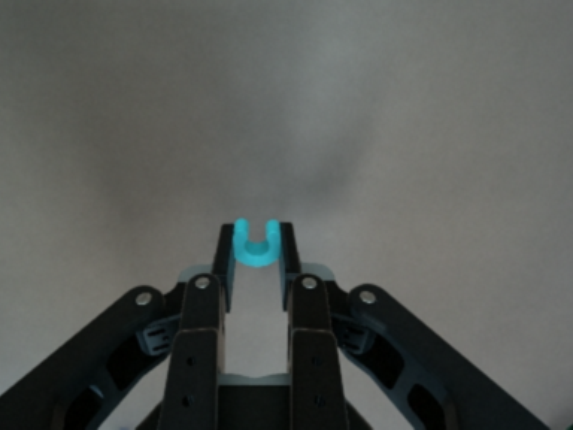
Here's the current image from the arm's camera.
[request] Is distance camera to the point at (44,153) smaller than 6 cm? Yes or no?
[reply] no
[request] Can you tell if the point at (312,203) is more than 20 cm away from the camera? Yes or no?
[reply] no
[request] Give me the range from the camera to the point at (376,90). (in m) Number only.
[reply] 0.132
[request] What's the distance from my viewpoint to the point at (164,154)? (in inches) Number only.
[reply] 5.4
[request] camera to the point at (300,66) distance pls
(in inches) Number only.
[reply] 4.8
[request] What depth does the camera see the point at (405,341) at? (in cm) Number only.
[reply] 8.1
